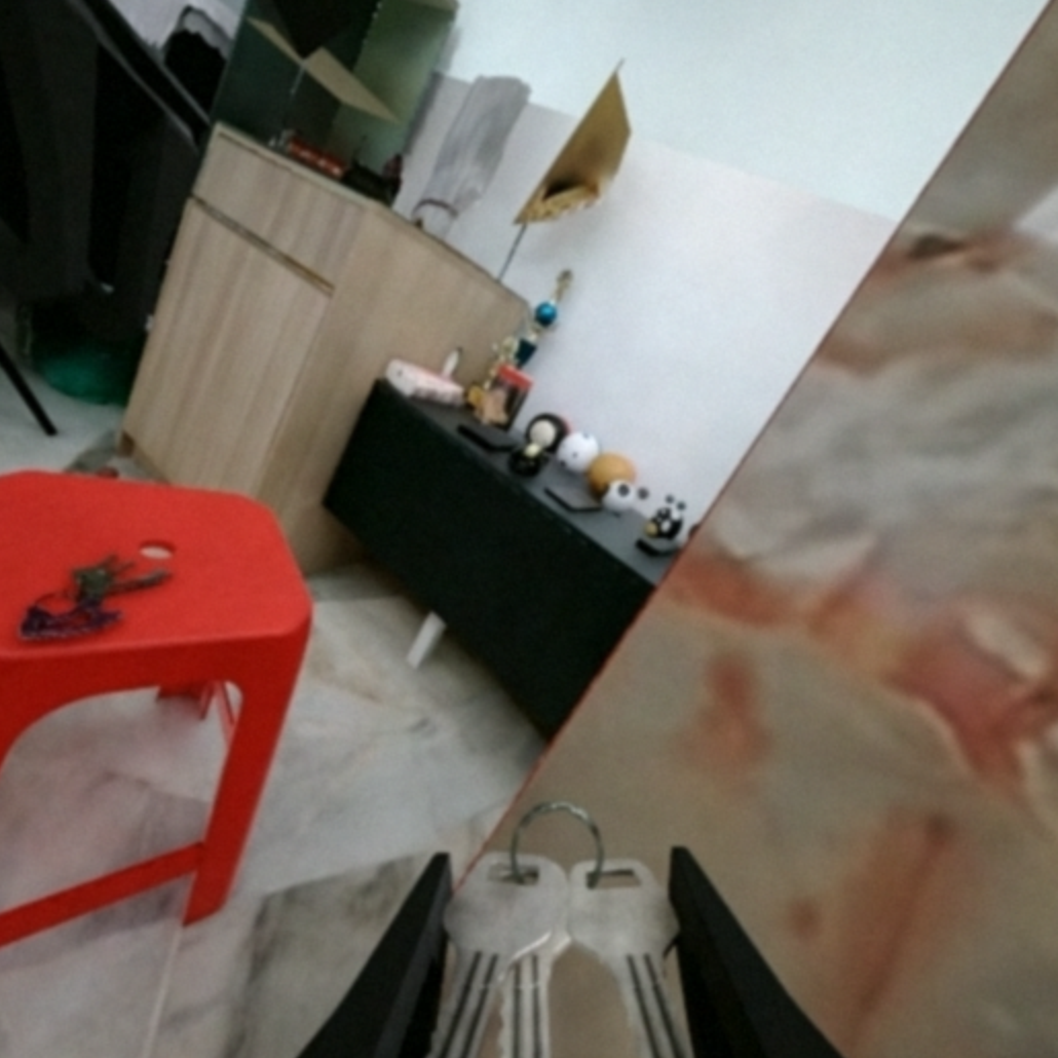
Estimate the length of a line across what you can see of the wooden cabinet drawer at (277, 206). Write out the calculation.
Real size ≈ 15.6 cm
Edge pixels: (261, 238), (295, 172)
Size in pixels = √((295 − 261)² + (238 − 172)²) = 74 px
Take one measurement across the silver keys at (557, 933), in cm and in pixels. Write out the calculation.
Real size ≈ 4.4 cm
Edge pixels: (444, 933), (679, 933)
Size in pixels = 679 − 444 = 235 px
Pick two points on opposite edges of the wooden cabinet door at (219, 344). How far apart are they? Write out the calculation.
Real size ≈ 62.2 cm
Edge pixels: (166, 479), (260, 244)
Size in pixels = √((260 − 166)² + (479 − 244)²) = 253 px
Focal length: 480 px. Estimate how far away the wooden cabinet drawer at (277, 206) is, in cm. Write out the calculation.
Depth = focal length × real size / size in pixels = 480 × 15.6 / 74 = 101.2 cm
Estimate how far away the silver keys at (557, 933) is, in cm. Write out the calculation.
Depth = focal length × real size / size in pixels = 480 × 4.4 / 235 = 9.0 cm
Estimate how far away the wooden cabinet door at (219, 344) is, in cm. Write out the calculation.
Depth = focal length × real size / size in pixels = 480 × 62.2 / 253 = 118.0 cm
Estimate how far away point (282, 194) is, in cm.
100.8
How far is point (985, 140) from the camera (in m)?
0.17
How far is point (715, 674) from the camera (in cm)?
18.8
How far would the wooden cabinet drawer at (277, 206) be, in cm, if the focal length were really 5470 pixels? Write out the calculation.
Depth = focal length × real size / size in pixels = 5470 × 15.6 / 74 = 1153.1 cm
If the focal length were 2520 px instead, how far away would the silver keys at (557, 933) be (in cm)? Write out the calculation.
Depth = focal length × real size / size in pixels = 2520 × 4.4 / 235 = 47.2 cm
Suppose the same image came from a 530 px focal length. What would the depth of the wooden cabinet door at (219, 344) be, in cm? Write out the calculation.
Depth = focal length × real size / size in pixels = 530 × 62.2 / 253 = 130.3 cm
